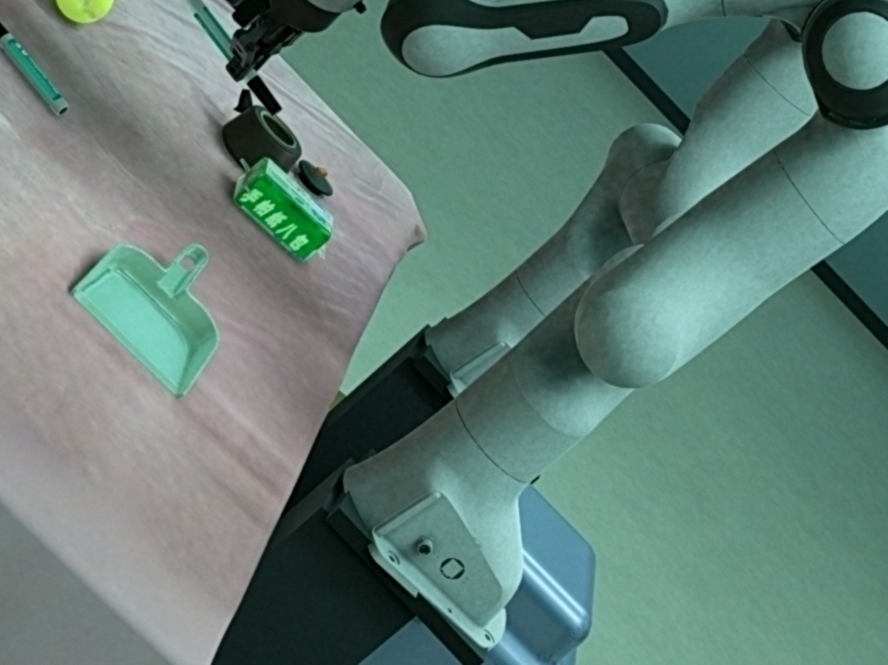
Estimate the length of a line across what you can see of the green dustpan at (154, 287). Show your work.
Physical size ≈ 13.9 cm
Endpoints: (113, 248), (216, 348)
Size in pixels = √((216 - 113)² + (348 - 248)²) = 144 px
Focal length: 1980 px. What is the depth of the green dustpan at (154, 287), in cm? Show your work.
Depth = focal length · physical size / size in pixels = 1980 · 13.9 / 144 = 191.1 cm
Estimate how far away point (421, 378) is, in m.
2.392
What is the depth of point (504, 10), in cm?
178.9
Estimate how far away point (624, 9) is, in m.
1.776
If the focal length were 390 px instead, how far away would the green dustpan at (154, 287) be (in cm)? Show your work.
Depth = focal length · physical size / size in pixels = 390 · 13.9 / 144 = 37.6 cm
